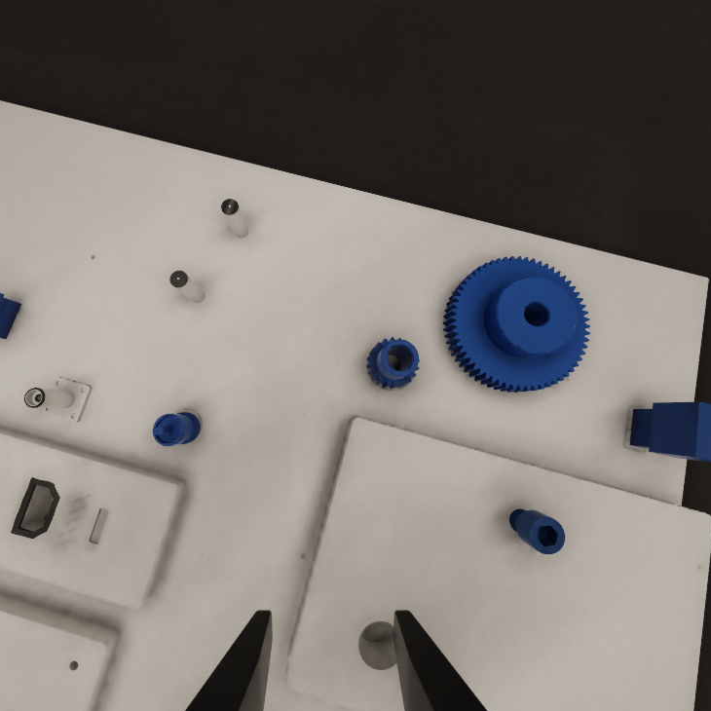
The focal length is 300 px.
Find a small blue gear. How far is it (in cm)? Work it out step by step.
Position in the image: (400, 351)
Endpoints: (392, 336), (392, 388)
Span in pixels = 388 − 336 = 52 px
Physical span ≈ 2.3 cm
Distance from the camera = focal length × physical span / span in pixels = 300 × 2.3 / 52 = 13.3 cm
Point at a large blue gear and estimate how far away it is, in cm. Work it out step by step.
Position in the image: (520, 323)
Endpoints: (467, 276), (567, 376)
Span in pixels = √((567 − 467)² + (376 − 276)²) = 141 px
Physical span ≈ 6.2 cm
Distance from the camera = focal length × physical span / span in pixels = 300 × 6.2 / 141 = 13.2 cm
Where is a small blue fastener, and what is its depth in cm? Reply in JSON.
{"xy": [542, 526], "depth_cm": 11.1}
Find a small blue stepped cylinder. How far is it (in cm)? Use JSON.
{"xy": [171, 426], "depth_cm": 12.5}
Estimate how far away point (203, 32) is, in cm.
17.3
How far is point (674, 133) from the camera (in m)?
0.165
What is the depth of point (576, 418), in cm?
13.9
